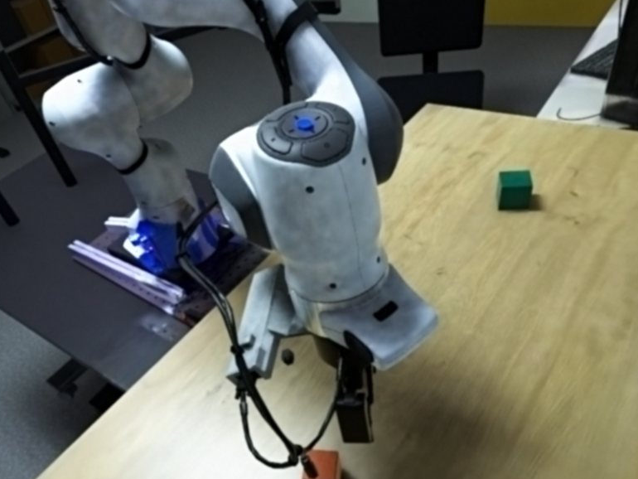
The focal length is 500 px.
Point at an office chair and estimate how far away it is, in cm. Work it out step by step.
Pixel: (472, 82)
Endpoints: (379, 30), (482, 29)
Apparent size = √((482 - 379)² + (30 - 29)²) = 103 px
Real size ≈ 43.5 cm
Distance = focal length × real size / apparent size = 500 × 43.5 / 103 = 211.2 cm
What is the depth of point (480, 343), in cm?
70.6
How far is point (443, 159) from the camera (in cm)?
104.5
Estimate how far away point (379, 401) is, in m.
0.671
